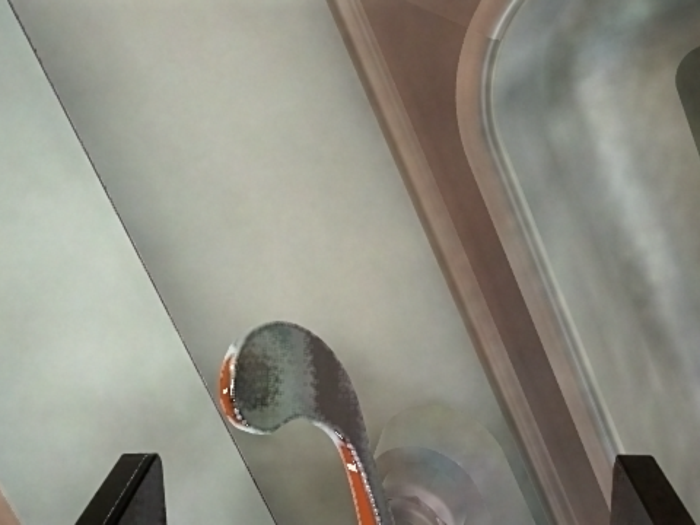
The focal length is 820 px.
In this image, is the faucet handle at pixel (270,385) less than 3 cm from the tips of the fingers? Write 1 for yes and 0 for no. 0
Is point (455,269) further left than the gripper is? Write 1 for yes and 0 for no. 0
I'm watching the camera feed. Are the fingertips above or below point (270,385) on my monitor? In the shot, the fingertips are below point (270,385).
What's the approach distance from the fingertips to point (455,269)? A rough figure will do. For the fingertips to be even with point (455,269), the arm must advance 12 cm.
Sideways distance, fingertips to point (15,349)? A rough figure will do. The lateral offset of point (15,349) from the gripper fingertips is 13 cm to the left.
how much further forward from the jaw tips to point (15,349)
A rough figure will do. Along the tool axis, point (15,349) sits beyond the tool tip by 11 cm.
